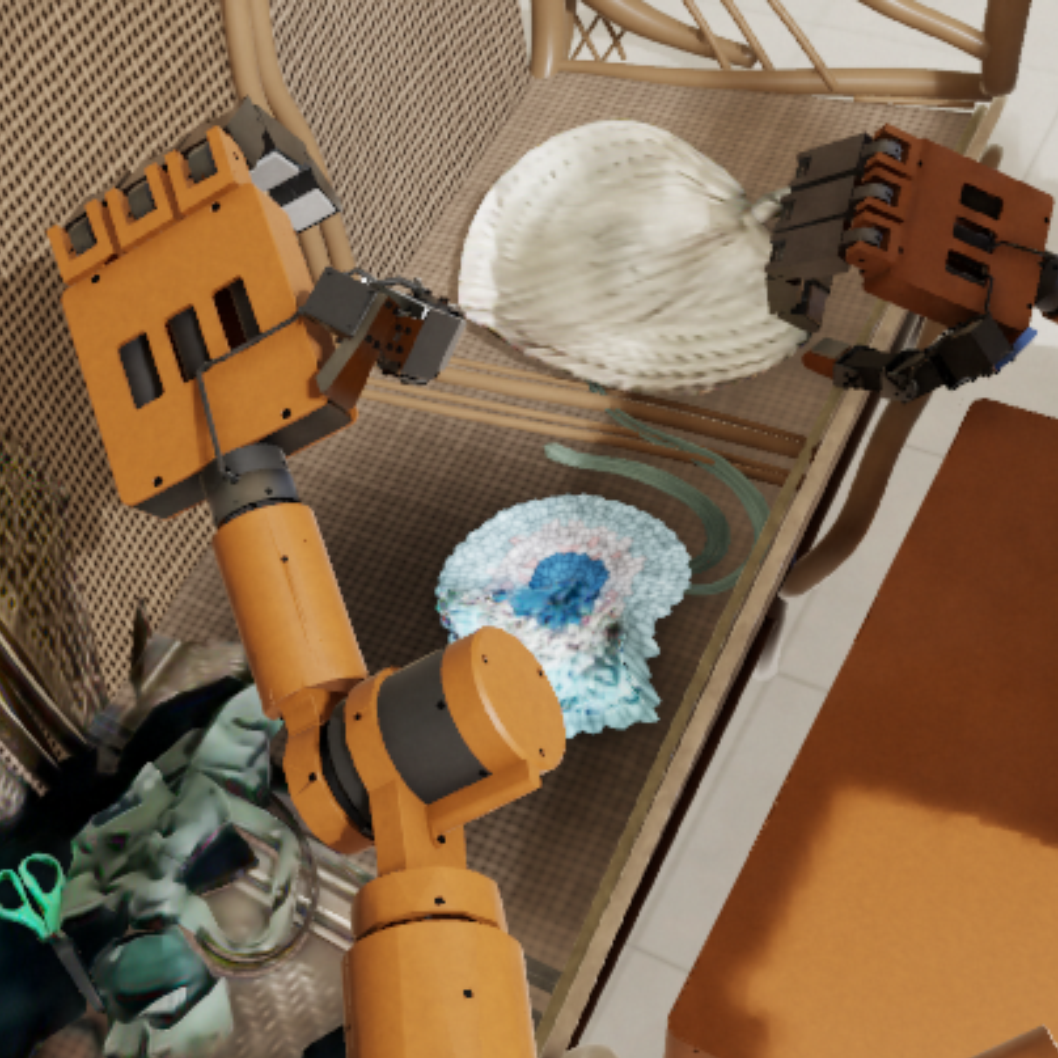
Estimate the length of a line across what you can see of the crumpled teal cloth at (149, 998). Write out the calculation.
Real size ≈ 8.3 cm
Endpoints: (105, 1004), (227, 988)
Size in the image = √((227 − 105)² + (1004 − 988)²) = 123 px
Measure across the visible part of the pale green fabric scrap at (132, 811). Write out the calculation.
Real size ≈ 6.3 cm
Endpoints: (102, 843), (164, 780)
Size in the image = √((164 − 102)² + (843 − 780)²) = 88 px
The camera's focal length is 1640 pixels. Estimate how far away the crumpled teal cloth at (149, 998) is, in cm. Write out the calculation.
Distance from the camera = focal length × real size ÷ size in the image = 1640 × 8.3 ÷ 123 = 110.7 cm
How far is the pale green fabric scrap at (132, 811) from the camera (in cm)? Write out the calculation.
Distance from the camera = focal length × real size ÷ size in the image = 1640 × 6.3 ÷ 88 = 117.4 cm
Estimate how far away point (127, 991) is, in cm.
110.3
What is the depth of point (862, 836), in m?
1.065
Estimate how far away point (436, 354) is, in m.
0.803
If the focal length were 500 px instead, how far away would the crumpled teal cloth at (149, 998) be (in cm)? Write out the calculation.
Distance from the camera = focal length × real size ÷ size in the image = 500 × 8.3 ÷ 123 = 33.7 cm
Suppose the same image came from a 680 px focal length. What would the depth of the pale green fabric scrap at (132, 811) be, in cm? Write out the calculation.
Distance from the camera = focal length × real size ÷ size in the image = 680 × 6.3 ÷ 88 = 48.7 cm
